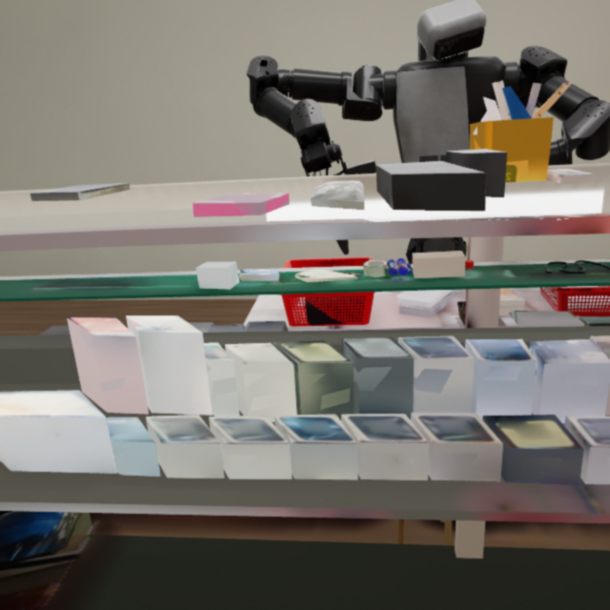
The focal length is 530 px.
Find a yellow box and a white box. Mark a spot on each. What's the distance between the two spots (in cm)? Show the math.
Yellow box: pixel (509, 138), depth: about 78.3 cm
White box: pixel (72, 448), depth: about 75.5 cm
Difference in the image plane: about 78.0 cm
Depth difference = 78.3 - 75.5 = 2.8 cm
Distance = sqrt(difference in the image plane^2 + depth difference^2) = sqrt(78.0^2 + 2.8^2) = 78.1 cm
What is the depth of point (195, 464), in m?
0.733
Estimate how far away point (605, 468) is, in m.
0.675
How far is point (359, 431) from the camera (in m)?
0.726
